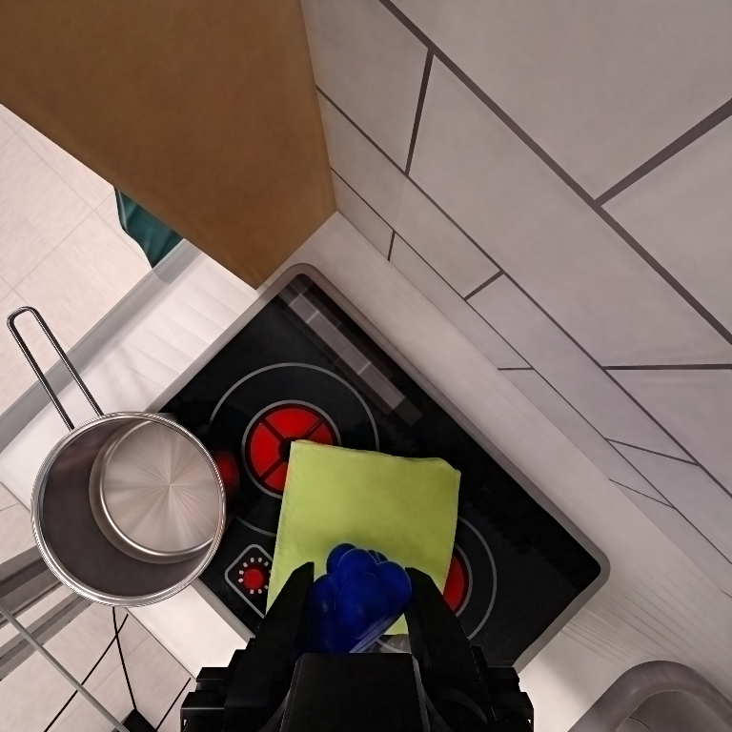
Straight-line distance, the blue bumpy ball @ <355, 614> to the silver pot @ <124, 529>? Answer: Straight line: 0.158 m.
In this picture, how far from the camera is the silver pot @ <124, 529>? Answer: Roughly 0.158 m.
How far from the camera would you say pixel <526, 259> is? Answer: Estimated at 0.081 m.
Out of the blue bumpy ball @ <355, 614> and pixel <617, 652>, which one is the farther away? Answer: I think pixel <617, 652>.
